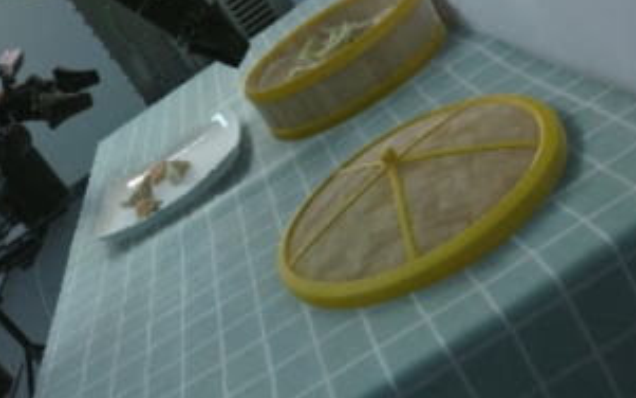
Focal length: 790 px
[request] From where this photo was taken, how far away is point [571, 394] in centimetres?
[reply] 51.6
[request] what depth is point [189, 115] at
Measure in centimetres.
[reply] 138.4
[request] Quick one: depth of the yellow rimmed steamer basket near [290, 100] in centimetres?
[reply] 92.7
[request] Could you figure out which of the yellow rimmed steamer lid near [442, 164] and the white plate near [216, 155] is farther away?
[reply] white plate
[request] So how far is the white plate near [216, 155] from point [571, 394] in centimetres?
[reply] 66.0
[request] Which has more distance from the camera: point [611, 257] or point [246, 375]?
[reply] point [246, 375]
[request] Estimate how far from the lens point [607, 356] is. Measure in centimetres.
[reply] 51.2
[request] Compute the depth of point [134, 310] in camera coordinates. Measure in centimetres.
[reply] 81.0
